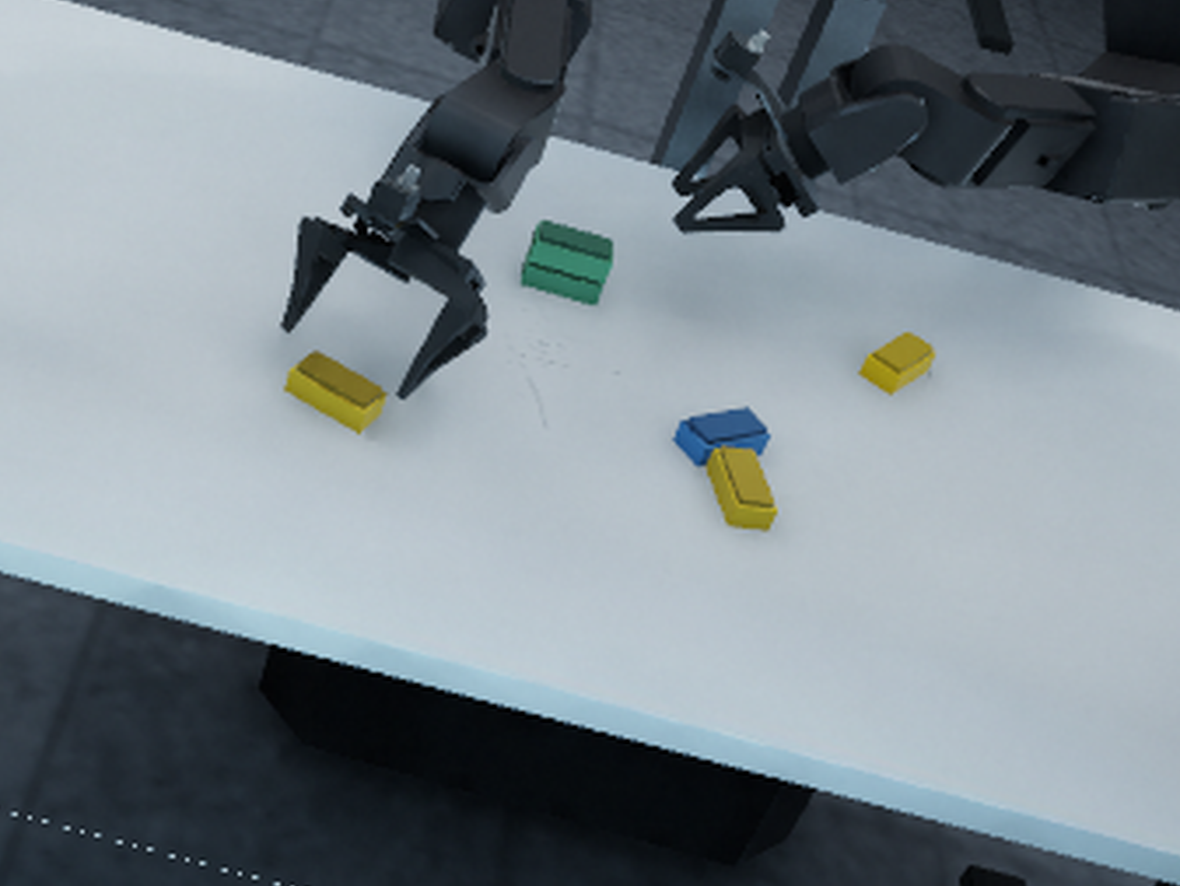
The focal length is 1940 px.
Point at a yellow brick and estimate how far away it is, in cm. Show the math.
Position in the image: (358, 404)
Endpoints: (294, 366), (379, 416)
Apparent span = √((379 - 294)² + (416 - 366)²) = 99 px
Physical span ≈ 6.9 cm
Depth = focal length · physical span / apparent span = 1940 · 6.9 / 99 = 135.2 cm
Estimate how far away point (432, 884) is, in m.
2.009
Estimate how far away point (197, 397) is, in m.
1.336
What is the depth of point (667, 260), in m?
1.633
